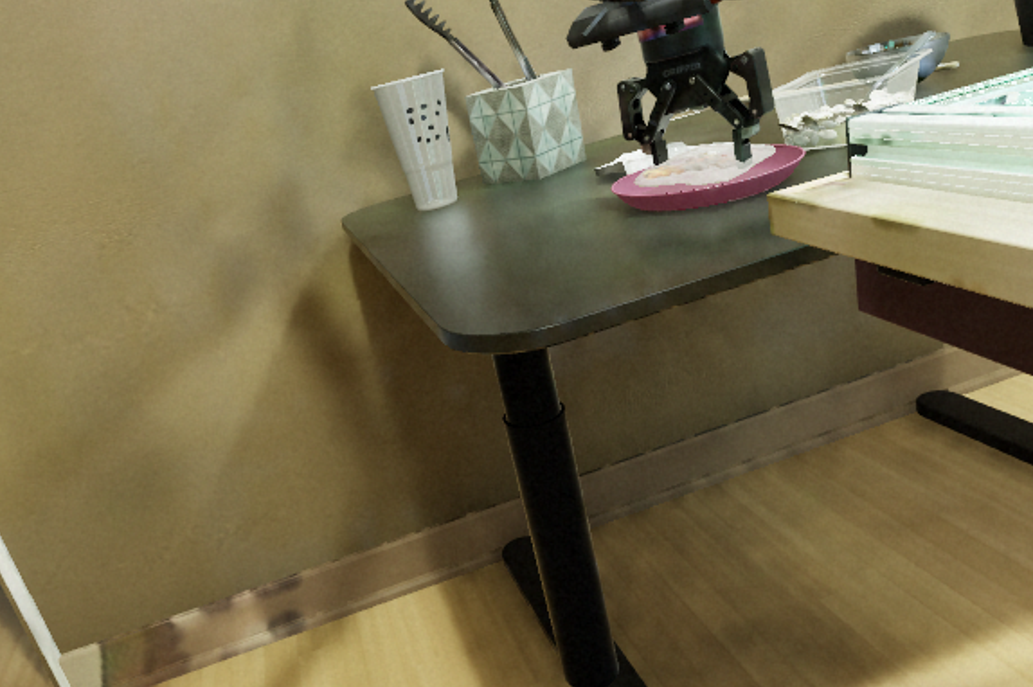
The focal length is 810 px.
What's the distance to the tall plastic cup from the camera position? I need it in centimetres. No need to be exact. approx. 104 cm
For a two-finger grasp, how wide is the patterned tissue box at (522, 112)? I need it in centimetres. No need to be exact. approx. 15 cm
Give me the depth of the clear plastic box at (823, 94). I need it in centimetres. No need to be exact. approx. 84 cm
